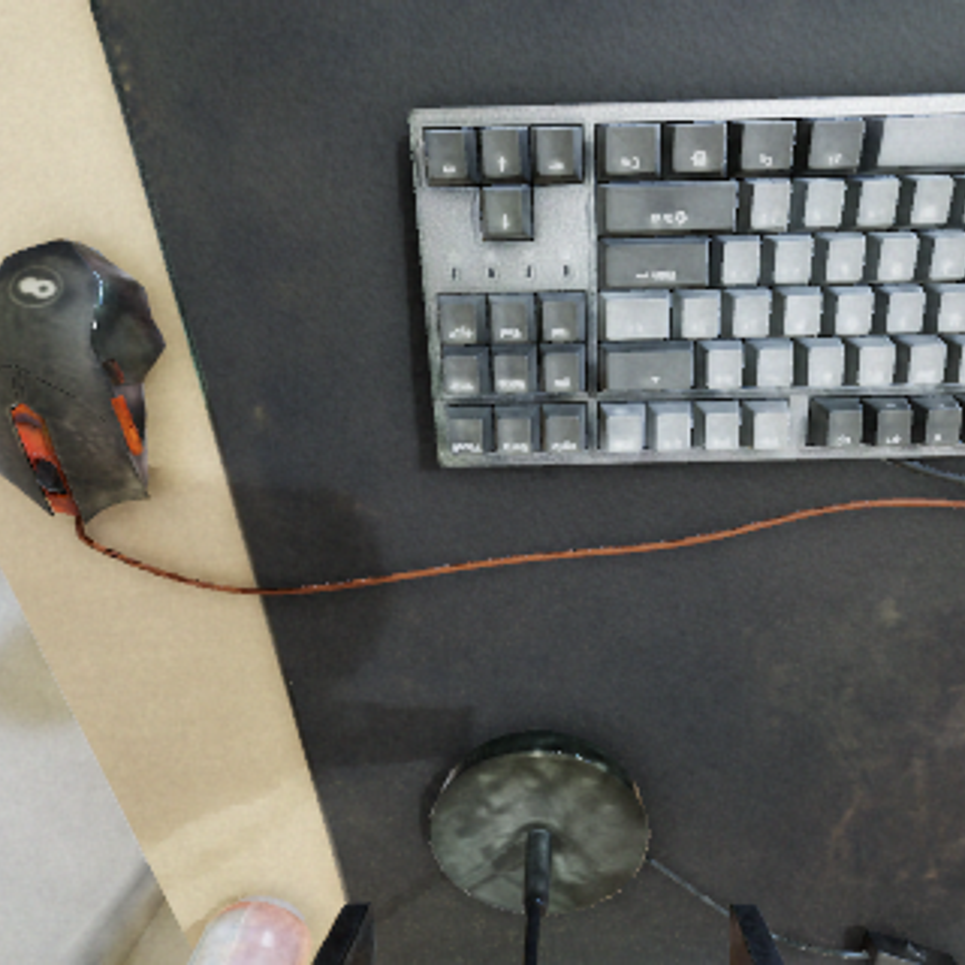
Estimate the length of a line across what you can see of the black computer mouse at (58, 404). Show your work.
Actual span ≈ 12.2 cm
Endpoints: (47, 512), (75, 241)
Span in pixels = √((75 - 47)² + (512 - 241)²) = 272 px
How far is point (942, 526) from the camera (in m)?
0.286
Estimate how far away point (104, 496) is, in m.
0.267
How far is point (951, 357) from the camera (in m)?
0.230
